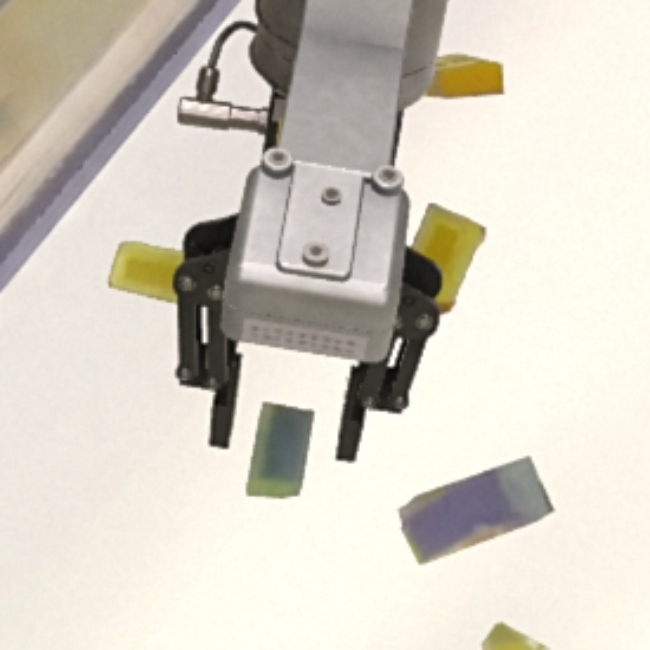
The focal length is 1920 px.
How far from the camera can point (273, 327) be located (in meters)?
0.478

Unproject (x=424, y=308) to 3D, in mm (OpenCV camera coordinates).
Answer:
(33, -5, 638)

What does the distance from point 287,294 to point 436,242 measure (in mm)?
291

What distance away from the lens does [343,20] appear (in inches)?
20.97

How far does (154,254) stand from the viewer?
2.450 ft

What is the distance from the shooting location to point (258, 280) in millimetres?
468

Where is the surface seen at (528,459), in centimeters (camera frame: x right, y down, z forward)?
(7.7, 5.1, 73.0)

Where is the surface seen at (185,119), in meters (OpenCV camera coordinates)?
(-0.045, -0.066, 0.614)

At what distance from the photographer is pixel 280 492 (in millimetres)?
721

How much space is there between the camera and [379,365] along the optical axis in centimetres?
66.3

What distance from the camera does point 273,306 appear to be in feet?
1.551

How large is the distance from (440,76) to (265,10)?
20.7cm

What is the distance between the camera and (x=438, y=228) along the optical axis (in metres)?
0.756

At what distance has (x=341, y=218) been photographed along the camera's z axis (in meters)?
0.480
